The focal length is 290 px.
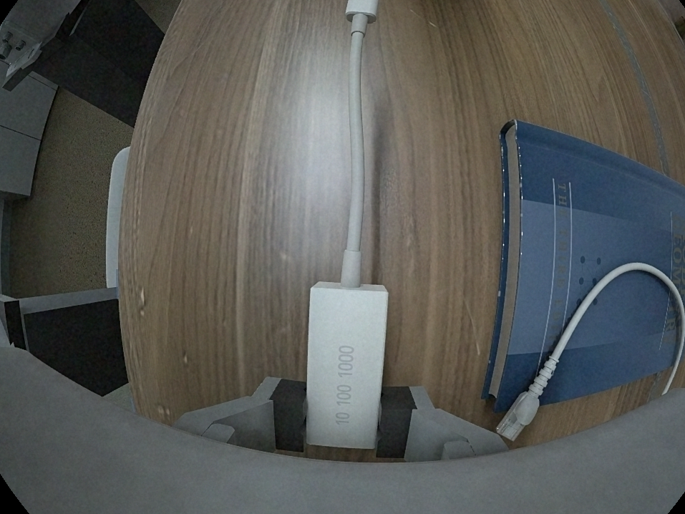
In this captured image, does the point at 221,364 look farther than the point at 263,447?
Yes

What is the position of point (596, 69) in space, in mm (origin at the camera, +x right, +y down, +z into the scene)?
(219, -161, 136)

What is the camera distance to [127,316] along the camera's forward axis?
15.7 cm

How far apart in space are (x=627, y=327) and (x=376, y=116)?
8.46 inches

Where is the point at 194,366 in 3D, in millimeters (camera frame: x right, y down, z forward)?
(-93, 69, 154)

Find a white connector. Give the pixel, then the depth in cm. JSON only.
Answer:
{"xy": [346, 351], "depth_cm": 7.2}

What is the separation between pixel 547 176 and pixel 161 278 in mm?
233

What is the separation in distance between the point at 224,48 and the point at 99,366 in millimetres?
428

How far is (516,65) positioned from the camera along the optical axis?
141mm

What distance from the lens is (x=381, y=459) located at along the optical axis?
14.8 cm

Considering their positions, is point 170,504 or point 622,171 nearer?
point 170,504

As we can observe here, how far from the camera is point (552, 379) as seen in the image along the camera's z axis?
0.122 metres

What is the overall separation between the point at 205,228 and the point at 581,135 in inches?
10.21

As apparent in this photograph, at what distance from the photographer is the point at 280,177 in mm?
150

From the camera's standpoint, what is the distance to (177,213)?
6.05 inches

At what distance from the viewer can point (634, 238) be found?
0.117 metres

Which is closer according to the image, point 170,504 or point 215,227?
point 170,504

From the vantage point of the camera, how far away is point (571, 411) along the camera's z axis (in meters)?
0.141
